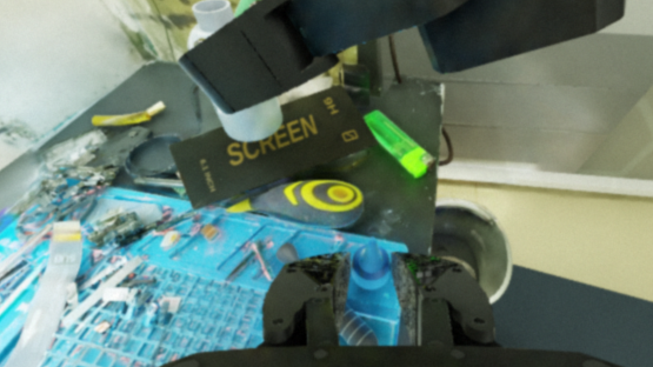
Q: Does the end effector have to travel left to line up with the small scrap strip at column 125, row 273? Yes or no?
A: yes
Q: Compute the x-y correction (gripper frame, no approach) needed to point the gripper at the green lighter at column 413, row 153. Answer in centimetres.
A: 3.9 right and 6.8 up
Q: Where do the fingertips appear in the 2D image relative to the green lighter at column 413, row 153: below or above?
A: below
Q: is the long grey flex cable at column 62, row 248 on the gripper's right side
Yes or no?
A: no
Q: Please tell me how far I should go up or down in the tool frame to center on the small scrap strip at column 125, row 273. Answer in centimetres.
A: 1.2 down
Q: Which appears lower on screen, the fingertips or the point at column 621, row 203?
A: the fingertips
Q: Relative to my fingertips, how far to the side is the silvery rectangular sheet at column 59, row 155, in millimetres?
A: 282 left
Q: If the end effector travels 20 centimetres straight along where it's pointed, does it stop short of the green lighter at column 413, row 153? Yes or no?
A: no
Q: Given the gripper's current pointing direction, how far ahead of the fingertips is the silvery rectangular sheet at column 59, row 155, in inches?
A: 3.6
